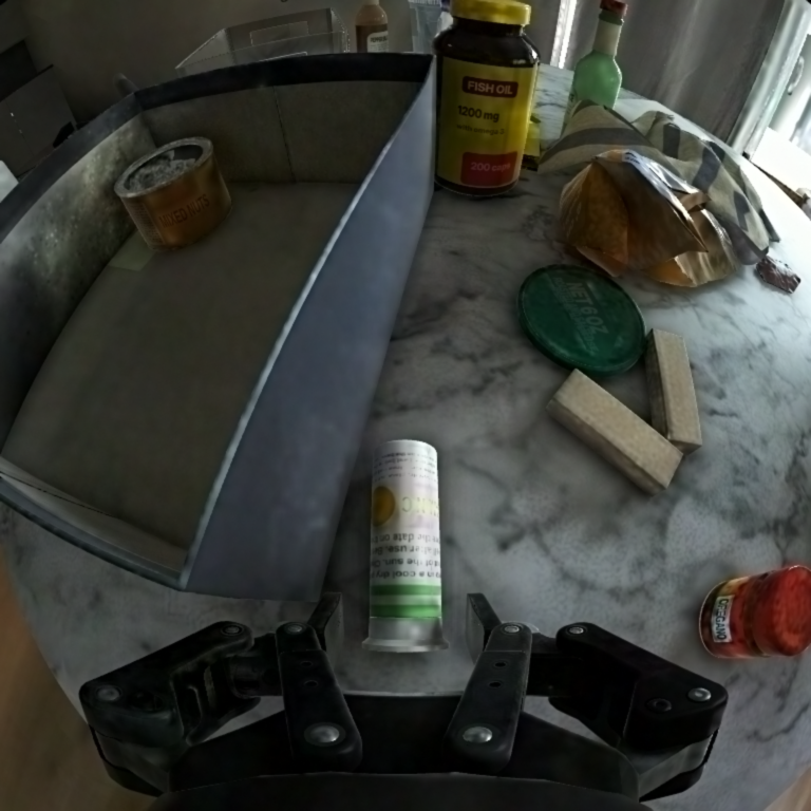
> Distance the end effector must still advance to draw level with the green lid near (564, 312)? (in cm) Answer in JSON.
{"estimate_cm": 6.5}
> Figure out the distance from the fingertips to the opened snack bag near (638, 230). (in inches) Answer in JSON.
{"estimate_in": 10.6}
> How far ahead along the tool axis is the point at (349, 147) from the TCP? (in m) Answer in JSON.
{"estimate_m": 0.090}
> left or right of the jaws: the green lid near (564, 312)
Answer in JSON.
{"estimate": "right"}
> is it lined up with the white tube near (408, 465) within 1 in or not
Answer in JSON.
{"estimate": false}
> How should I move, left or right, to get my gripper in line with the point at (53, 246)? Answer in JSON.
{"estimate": "left"}
